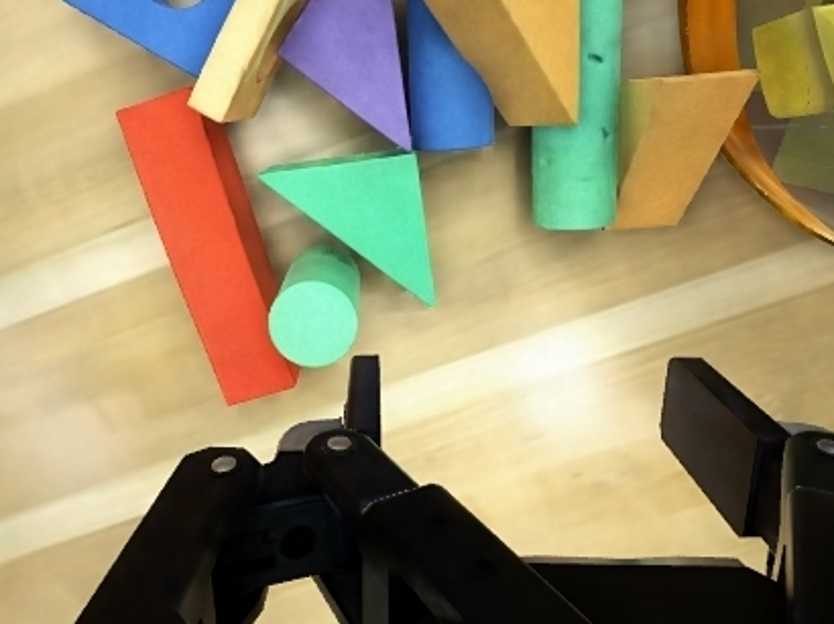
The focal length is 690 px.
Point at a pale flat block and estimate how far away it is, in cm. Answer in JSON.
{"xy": [265, 13], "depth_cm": 25.9}
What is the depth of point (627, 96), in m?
0.303
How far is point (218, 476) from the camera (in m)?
0.106
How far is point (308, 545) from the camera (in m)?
0.112
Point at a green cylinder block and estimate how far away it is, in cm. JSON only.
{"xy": [326, 279], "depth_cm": 29.4}
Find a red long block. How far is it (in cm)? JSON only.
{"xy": [214, 190], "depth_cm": 31.4}
